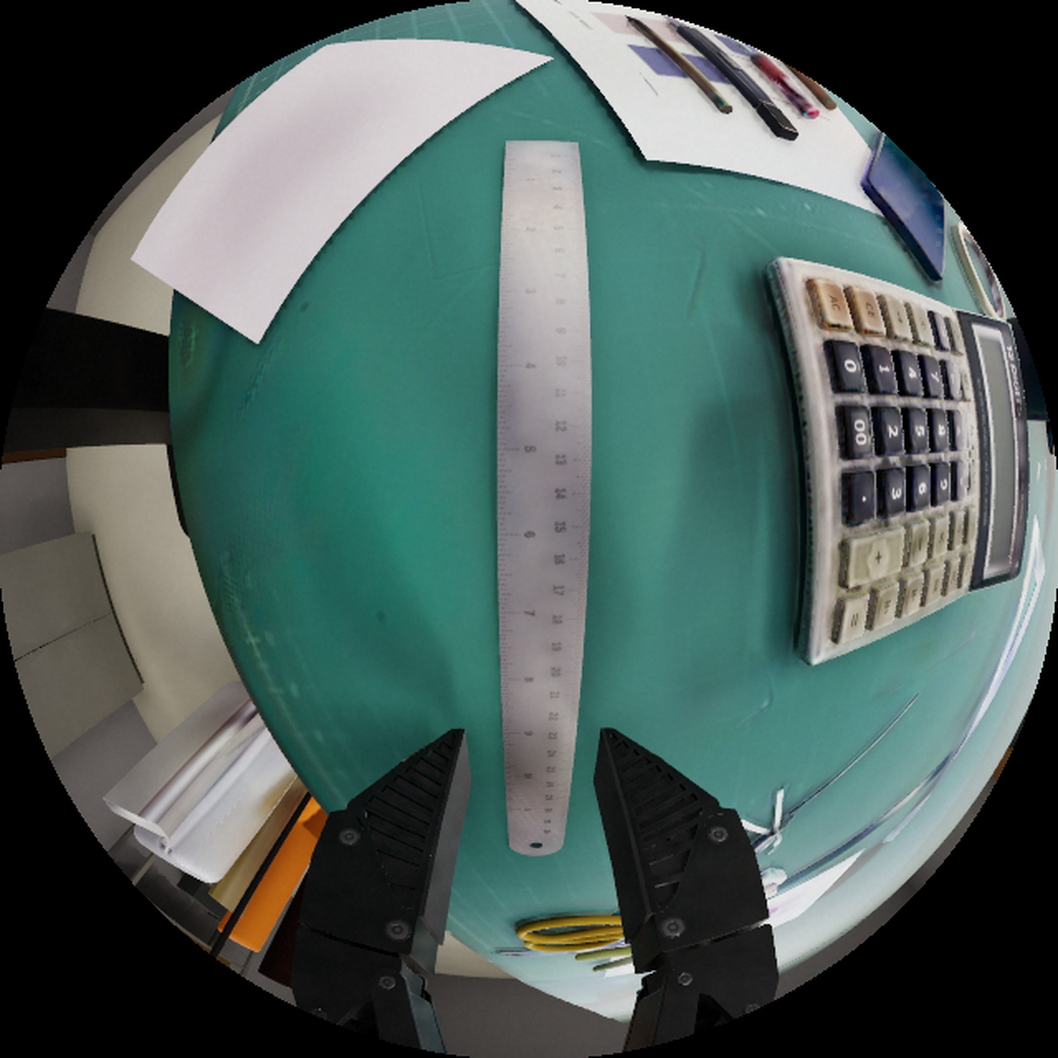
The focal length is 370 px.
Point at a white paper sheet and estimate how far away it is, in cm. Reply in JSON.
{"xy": [243, 233], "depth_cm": 8.7}
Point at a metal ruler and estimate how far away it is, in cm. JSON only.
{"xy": [539, 187], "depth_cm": 8.8}
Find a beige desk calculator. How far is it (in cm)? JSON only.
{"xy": [883, 352], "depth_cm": 7.9}
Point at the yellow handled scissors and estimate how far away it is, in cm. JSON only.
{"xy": [572, 941], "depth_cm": 16.3}
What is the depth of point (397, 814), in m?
0.068
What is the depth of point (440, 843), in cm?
6.2
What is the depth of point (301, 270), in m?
0.093
